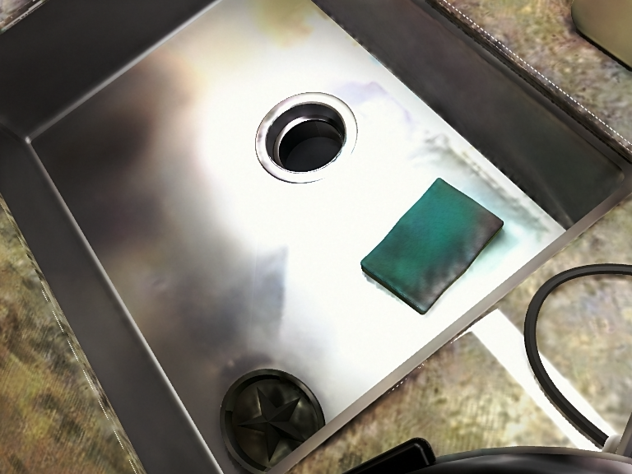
How far is point [344, 313] from me, looking through this camera (cm)?
=> Around 53 centimetres
I need to know which is nearer the camera, the sponge located at [453, 216] or point [6, 130].
=> The sponge located at [453, 216]
Hey, which is nearer the camera, point [594, 164] or point [334, 446]?
=> Point [334, 446]
How far does point [629, 71] sit from the sponge located at [453, 216] (cm)?
=> Around 18 centimetres
Find the depth of point [95, 113]. In cm, please.
=> Around 69 centimetres
